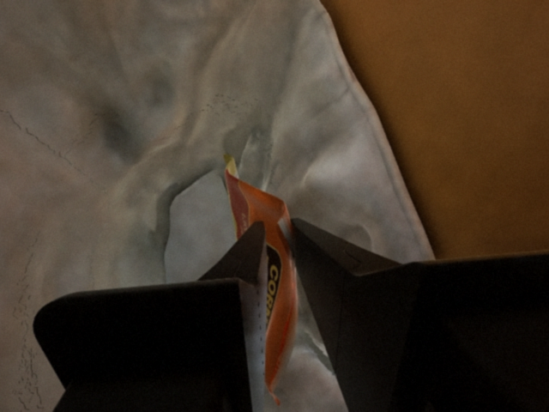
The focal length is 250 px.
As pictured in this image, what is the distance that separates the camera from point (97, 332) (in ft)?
0.109

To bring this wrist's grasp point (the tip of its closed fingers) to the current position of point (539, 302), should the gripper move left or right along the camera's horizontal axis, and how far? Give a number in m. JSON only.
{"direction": "right", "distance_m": 0.042}

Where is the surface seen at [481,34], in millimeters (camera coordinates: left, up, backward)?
(-77, 64, -96)

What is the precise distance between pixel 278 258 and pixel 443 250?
3.09 inches

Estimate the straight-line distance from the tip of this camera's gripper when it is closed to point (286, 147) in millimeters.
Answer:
83

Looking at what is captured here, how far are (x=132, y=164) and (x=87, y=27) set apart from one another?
91mm

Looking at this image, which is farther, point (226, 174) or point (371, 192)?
point (226, 174)

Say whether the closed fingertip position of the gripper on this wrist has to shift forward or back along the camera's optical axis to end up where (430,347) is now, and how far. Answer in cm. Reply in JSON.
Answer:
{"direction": "back", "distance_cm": 6.9}

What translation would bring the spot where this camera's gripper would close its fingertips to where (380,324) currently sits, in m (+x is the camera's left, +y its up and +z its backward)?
(-0.020, -0.011, 0.062)

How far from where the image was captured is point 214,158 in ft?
0.841

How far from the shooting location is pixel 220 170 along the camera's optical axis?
0.270 m

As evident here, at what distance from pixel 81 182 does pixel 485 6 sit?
0.228 meters

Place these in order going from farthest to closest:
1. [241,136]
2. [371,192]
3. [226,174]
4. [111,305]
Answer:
[241,136], [226,174], [371,192], [111,305]

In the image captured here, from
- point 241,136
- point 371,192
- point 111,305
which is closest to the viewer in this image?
point 111,305

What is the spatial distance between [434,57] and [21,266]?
9.06 inches

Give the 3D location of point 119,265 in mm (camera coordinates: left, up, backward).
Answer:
(168, -64, -256)

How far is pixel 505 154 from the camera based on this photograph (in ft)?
0.318

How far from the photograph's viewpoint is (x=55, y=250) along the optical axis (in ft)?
0.533

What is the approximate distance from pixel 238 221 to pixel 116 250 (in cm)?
16.5

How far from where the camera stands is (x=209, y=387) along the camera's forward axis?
0.114 ft

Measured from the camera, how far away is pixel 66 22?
11.4 centimetres

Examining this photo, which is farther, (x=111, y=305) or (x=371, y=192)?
(x=371, y=192)

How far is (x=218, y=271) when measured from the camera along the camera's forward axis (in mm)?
61

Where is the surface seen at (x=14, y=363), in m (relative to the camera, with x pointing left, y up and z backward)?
(0.127, -0.076, -0.112)

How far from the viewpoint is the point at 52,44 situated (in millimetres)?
117

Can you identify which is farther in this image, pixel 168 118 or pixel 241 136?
pixel 241 136

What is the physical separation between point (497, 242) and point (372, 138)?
68mm
